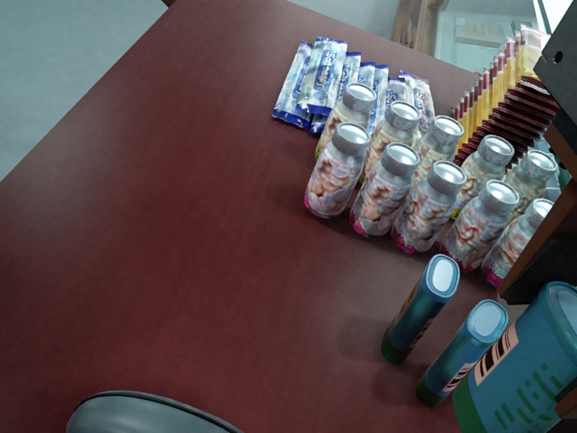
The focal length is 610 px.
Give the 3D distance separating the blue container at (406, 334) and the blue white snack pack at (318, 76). 0.341 m
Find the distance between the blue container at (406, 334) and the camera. 0.412 m
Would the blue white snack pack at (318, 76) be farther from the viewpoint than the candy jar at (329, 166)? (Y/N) Y
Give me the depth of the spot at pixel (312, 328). 0.436 m
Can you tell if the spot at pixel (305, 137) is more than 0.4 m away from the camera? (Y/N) Y
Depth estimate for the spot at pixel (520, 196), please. 0.541 m
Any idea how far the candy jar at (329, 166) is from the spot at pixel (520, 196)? 0.181 m
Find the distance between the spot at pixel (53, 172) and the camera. 0.475 m
